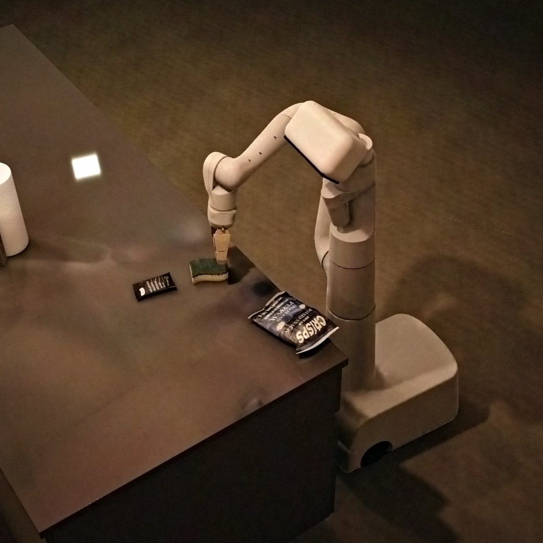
distance from the point at column 285, row 401 to the blue potato chips bag at pixel column 311, row 326	0.7 feet.
Euclidean distance the snack bar at pixel column 163, row 284 to the point at column 288, row 330	1.4 feet.
the blue potato chips bag at pixel column 311, row 326 z distance from camera	8.7 feet.
